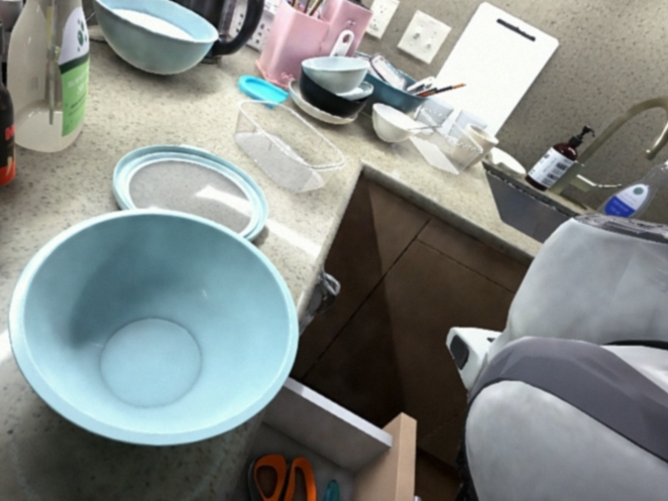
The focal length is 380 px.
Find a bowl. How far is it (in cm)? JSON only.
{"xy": [137, 332], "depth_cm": 31.8}
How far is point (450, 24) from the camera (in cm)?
116.5
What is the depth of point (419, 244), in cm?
87.2
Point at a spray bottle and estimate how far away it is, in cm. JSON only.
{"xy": [47, 19], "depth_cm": 36.4}
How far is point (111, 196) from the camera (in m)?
0.428
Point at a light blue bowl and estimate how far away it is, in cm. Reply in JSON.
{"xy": [151, 54], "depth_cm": 64.0}
